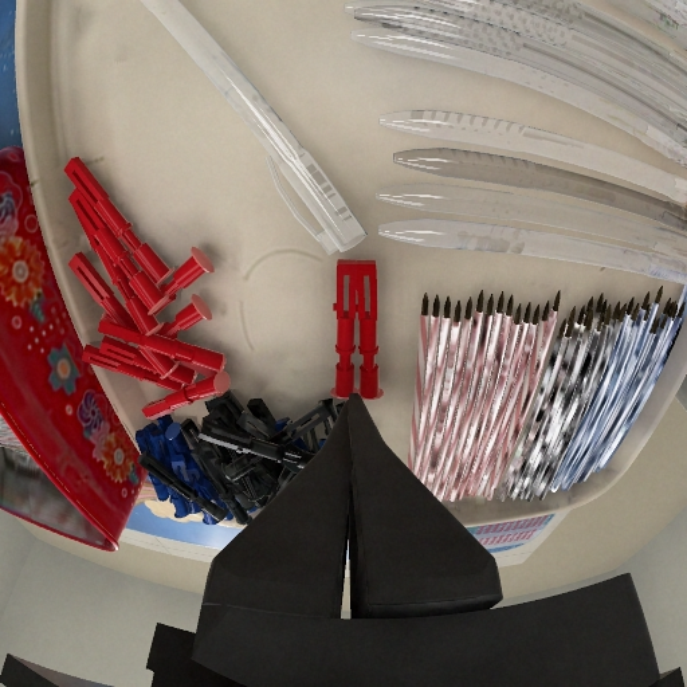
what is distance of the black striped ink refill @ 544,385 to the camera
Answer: Approximately 0.132 meters
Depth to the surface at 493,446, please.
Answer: Approximately 0.152 meters
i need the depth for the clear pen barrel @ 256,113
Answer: Approximately 0.077 meters
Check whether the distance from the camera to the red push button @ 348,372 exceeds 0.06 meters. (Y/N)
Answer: Y
